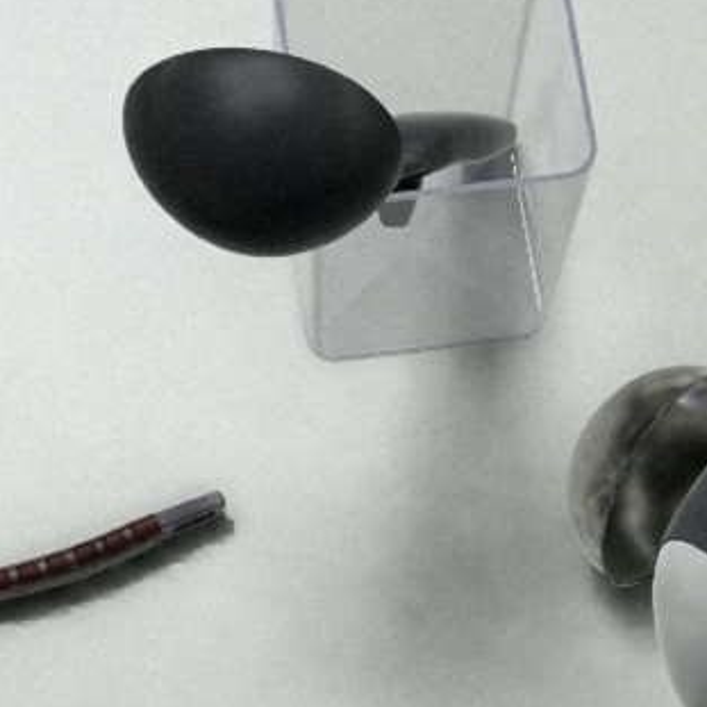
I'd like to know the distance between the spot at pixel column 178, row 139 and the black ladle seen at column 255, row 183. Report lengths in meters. 0.03
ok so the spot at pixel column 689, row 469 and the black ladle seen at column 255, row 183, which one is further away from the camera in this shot spot at pixel column 689, row 469
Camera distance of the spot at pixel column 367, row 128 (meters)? 1.46
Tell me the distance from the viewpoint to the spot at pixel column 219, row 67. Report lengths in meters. 1.46
